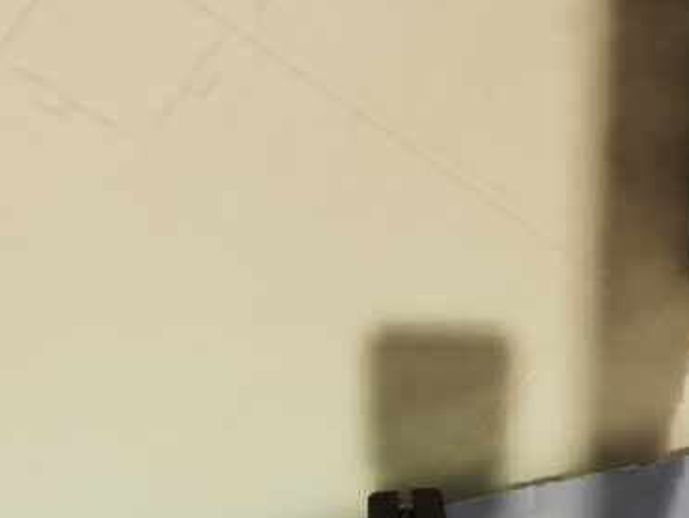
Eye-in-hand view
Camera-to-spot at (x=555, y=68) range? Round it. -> The depth is 17 cm.
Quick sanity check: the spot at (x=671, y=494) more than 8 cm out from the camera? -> yes
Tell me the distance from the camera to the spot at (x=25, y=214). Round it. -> It's about 17 cm away.
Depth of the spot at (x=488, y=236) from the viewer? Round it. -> Maybe 18 cm.
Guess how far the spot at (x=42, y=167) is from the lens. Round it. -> It's roughly 16 cm from the lens.
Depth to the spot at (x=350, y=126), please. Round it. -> Depth: 17 cm.
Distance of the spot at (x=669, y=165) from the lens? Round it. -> 18 cm, roughly.
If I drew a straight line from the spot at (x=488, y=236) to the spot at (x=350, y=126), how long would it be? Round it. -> Close to 5 cm.
